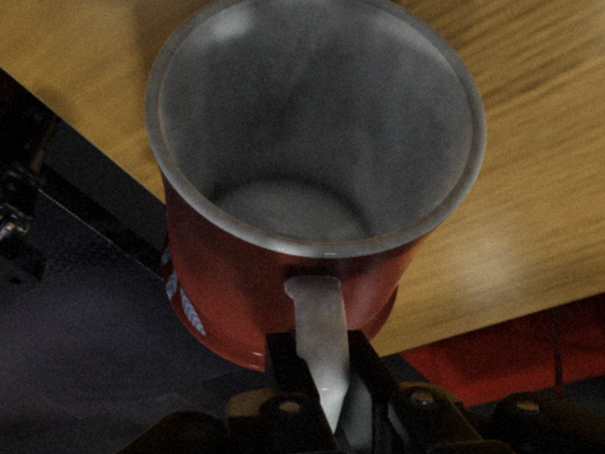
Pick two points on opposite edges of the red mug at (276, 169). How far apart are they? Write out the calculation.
Physical span ≈ 8.0 cm
Edge pixels: (144, 95), (418, 248)
Apparent span = √((418 - 144)² + (248 - 95)²) = 314 px
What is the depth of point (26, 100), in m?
0.321
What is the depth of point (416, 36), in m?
0.197
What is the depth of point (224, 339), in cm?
23.7
